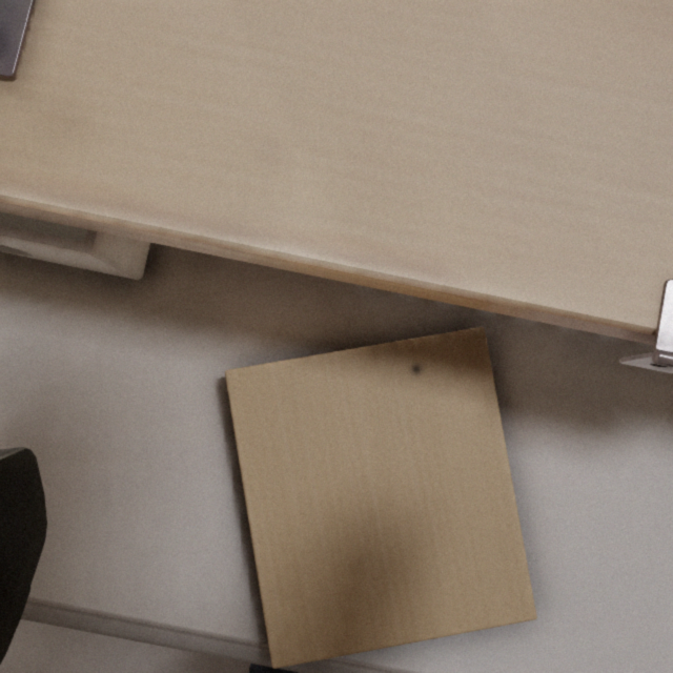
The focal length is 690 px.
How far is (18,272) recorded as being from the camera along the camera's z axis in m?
0.198

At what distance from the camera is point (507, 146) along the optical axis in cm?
14.0

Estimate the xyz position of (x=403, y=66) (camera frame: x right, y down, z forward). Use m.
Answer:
(0.014, -0.055, 0.140)

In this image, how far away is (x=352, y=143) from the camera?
13.9 cm

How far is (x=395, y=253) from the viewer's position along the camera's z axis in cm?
13.8

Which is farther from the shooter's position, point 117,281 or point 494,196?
point 117,281

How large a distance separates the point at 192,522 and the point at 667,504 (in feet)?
0.447

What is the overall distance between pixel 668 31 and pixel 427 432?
4.28 inches

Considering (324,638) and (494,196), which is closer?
(494,196)

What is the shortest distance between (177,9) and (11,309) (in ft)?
0.334

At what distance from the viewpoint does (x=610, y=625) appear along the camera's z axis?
0.647ft

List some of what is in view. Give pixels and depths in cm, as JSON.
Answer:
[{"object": "small light wooden block", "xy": [386, 475], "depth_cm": 18.6}]

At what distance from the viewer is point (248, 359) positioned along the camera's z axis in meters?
0.198

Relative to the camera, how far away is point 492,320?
20.1cm

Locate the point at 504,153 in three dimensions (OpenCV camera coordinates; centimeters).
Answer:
(3.4, -3.7, 14.0)

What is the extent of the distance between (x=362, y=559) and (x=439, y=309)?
7.3 centimetres

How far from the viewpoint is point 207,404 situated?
0.197 meters
